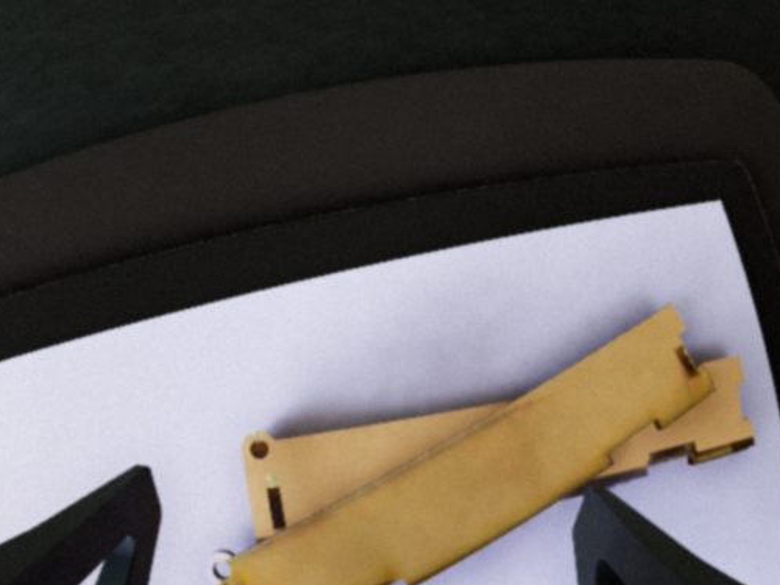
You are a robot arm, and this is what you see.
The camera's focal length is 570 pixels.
Compared with the fingertips, the spot at pixel (x=248, y=439) sits off to the side by 2.8 cm left.
The side-to-side move that centers the gripper on the spot at pixel (x=621, y=448) is 6.2 cm right.
Looking down the gripper's axis, the fingertips are behind the spot at pixel (x=248, y=439) by 2.1 cm.
